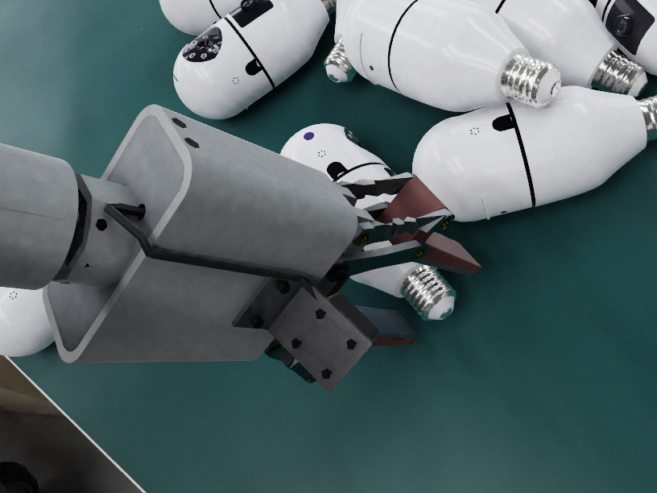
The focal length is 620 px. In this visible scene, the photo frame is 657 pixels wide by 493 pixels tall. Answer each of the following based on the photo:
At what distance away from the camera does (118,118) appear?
0.560 metres

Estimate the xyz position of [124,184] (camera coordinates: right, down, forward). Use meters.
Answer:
(-0.066, -0.020, 0.203)

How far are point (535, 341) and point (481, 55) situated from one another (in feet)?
0.537

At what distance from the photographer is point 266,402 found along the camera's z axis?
15.67 inches

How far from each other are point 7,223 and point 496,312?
282mm

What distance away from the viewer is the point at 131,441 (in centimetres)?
42.0

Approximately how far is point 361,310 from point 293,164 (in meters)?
0.123

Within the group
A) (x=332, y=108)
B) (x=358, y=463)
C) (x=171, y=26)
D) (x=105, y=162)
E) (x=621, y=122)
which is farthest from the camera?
(x=171, y=26)

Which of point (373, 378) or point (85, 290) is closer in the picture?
point (85, 290)

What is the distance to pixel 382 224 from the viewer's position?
0.253 meters

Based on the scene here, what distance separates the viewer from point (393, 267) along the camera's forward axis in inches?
13.84

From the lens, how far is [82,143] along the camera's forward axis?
22.13 inches

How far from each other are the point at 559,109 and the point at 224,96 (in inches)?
9.62

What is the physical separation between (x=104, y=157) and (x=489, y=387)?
0.379 meters

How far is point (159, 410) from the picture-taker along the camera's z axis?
1.385 feet

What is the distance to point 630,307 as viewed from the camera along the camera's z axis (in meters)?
0.347

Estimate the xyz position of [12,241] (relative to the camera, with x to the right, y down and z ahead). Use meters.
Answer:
(-0.083, -0.001, 0.164)

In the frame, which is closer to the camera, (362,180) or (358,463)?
(362,180)

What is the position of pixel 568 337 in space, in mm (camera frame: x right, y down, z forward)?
(135, 51, 351)

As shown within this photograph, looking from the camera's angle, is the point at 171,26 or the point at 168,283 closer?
the point at 168,283

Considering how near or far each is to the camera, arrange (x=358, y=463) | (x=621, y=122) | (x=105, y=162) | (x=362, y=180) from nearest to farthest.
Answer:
(x=362, y=180)
(x=621, y=122)
(x=358, y=463)
(x=105, y=162)

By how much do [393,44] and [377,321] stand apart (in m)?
0.164

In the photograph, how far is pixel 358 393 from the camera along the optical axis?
38.0 cm
